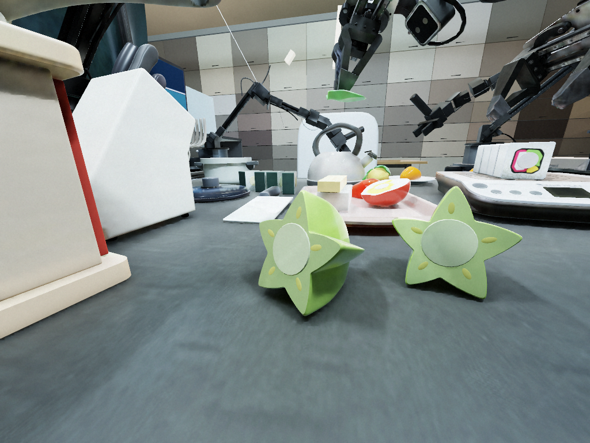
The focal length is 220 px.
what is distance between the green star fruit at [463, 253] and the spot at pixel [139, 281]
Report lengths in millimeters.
164
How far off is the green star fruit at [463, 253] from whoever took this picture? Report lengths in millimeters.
102
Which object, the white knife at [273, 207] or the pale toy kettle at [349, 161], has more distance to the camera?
pale toy kettle
